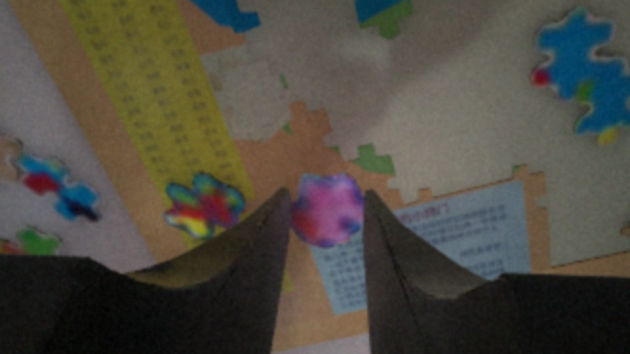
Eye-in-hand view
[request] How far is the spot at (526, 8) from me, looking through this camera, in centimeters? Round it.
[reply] I'd say 15 cm.
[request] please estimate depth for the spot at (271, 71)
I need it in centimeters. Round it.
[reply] 17 cm, roughly.
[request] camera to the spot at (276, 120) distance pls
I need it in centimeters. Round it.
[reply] 17 cm from the camera.
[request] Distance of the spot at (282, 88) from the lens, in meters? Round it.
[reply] Maybe 0.17 m.
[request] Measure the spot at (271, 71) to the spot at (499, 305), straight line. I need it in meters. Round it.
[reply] Estimated: 0.15 m.
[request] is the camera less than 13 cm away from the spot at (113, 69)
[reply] No.
